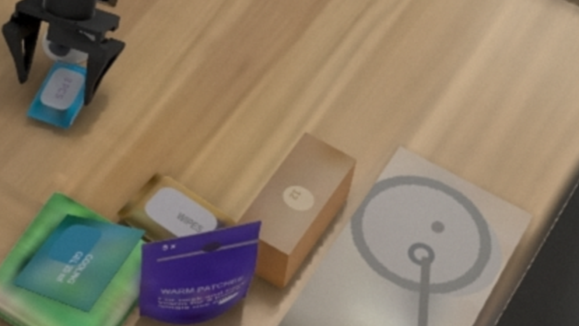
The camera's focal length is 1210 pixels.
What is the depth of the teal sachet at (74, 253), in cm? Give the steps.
Physical span ≈ 8.3 cm
Opposite edges: (49, 236), (110, 279)
Span in pixels = sqrt((110 - 49)^2 + (279 - 236)^2) = 75 px
Depth = focal length * physical span / span in pixels = 1210 * 8.3 / 75 = 133.9 cm
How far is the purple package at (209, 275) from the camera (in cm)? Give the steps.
Physical span ≈ 11.8 cm
Opposite edges: (140, 289), (255, 266)
Span in pixels = sqrt((255 - 140)^2 + (289 - 266)^2) = 117 px
Depth = focal length * physical span / span in pixels = 1210 * 11.8 / 117 = 122.0 cm
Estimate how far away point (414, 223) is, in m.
1.367
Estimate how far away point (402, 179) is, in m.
1.397
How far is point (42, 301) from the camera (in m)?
1.254
